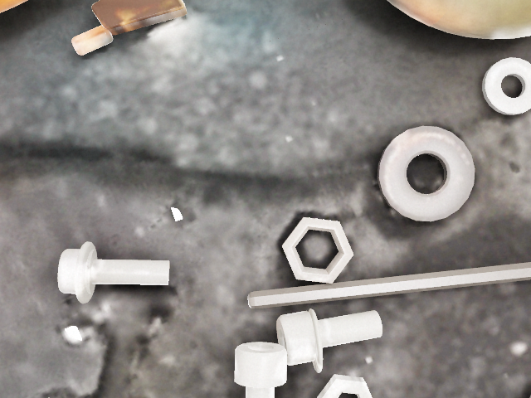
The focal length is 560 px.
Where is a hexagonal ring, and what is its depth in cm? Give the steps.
Pixel: (345, 254)
Endpoints: (282, 246), (353, 254)
Size in the image = √((353 − 282)² + (254 − 246)²) = 71 px
Real size ≈ 1.4 cm
Distance from the camera = focal length × real size ÷ size in the image = 560 × 1.4 ÷ 71 = 11.0 cm
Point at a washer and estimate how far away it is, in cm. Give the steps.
Pixel: (418, 209)
Endpoints: (377, 173), (474, 173)
Size in the image = 474 − 377 = 97 px
Real size ≈ 2.0 cm
Distance from the camera = focal length × real size ÷ size in the image = 560 × 2.0 ÷ 97 = 11.5 cm
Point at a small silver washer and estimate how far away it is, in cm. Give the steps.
Pixel: (518, 103)
Endpoints: (506, 59), (506, 114)
Size in the image = 114 − 59 = 55 px
Real size ≈ 1.1 cm
Distance from the camera = focal length × real size ÷ size in the image = 560 × 1.1 ÷ 55 = 11.2 cm
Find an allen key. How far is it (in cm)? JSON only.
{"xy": [517, 270], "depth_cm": 11.3}
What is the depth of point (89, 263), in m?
0.109
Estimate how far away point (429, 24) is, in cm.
10.5
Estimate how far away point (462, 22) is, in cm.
9.7
